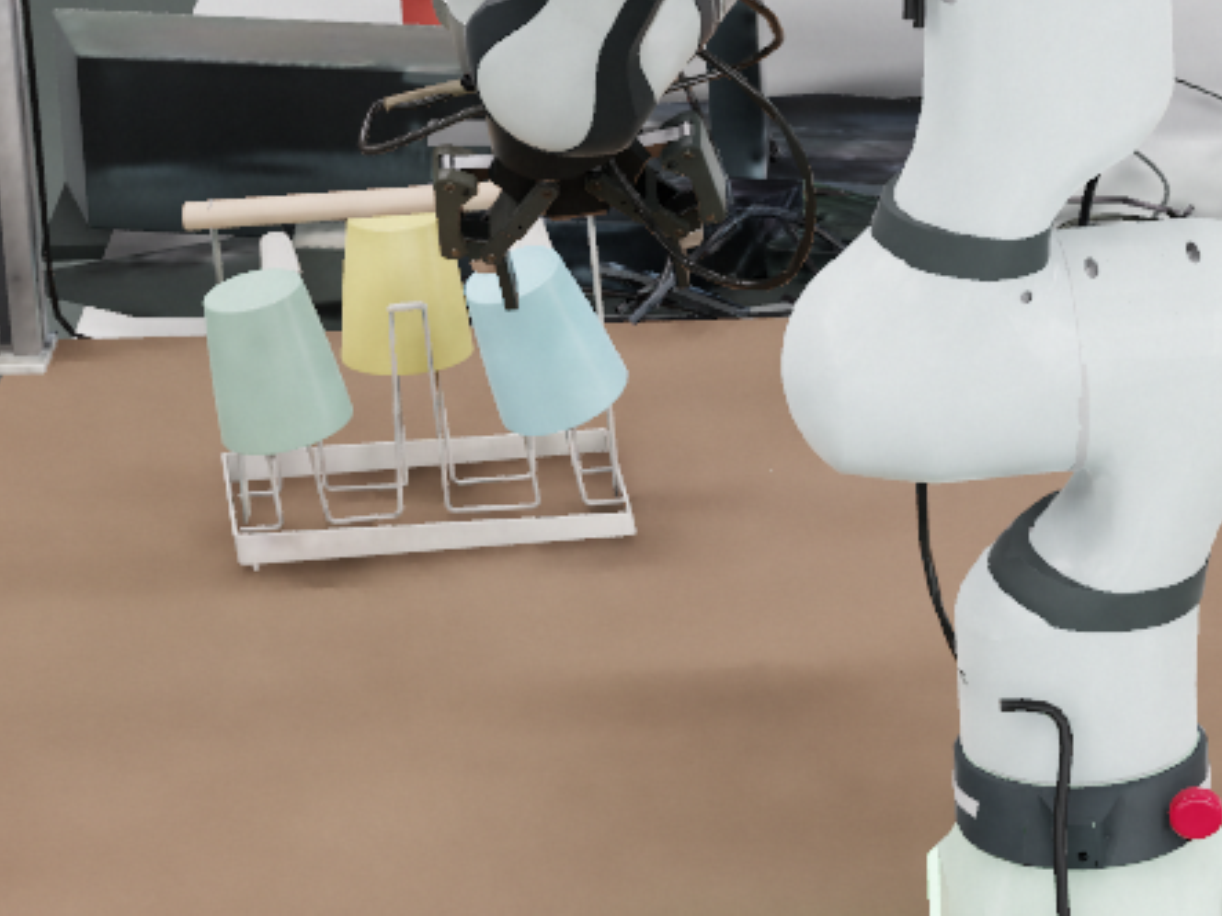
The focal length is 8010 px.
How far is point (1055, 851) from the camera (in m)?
3.649
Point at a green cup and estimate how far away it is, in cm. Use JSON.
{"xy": [260, 324], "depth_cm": 436.2}
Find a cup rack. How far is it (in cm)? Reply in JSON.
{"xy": [340, 459], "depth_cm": 455.4}
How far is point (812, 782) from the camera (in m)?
4.108
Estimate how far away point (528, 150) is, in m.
4.108
